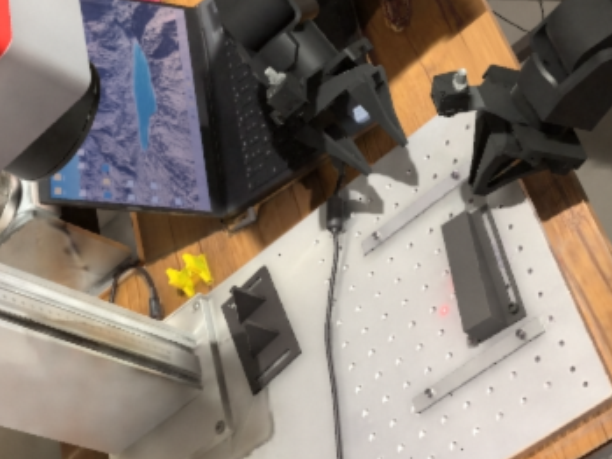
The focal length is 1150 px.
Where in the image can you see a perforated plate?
(384, 437)

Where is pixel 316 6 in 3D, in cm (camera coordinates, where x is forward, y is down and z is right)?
(106.3, -20.8, 1.0)

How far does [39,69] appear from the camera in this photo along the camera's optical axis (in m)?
0.644

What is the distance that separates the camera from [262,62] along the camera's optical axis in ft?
3.426

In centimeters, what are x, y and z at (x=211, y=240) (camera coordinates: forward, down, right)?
(132.3, 1.3, -10.8)

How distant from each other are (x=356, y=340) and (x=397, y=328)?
0.049 metres

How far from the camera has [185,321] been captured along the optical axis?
1268 mm

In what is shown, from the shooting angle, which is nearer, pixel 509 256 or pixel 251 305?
pixel 509 256

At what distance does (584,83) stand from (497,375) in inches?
10.32

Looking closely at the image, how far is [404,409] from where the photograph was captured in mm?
1037

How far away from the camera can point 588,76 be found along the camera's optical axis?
881 millimetres

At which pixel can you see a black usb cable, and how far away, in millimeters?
(334, 204), 1163 millimeters

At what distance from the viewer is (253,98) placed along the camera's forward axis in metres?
1.325

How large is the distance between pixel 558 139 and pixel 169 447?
534mm

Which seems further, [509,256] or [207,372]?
[207,372]

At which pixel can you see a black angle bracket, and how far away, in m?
(472, 247), 1.019 m

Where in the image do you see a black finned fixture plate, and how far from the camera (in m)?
(267, 321), 1.190 m

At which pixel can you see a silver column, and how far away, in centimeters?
[6, 374], 110.3 centimeters

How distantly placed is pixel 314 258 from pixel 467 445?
11.20 inches

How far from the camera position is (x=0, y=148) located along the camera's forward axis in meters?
0.684

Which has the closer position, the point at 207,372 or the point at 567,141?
the point at 567,141

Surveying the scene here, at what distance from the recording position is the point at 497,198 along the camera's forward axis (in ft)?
3.426
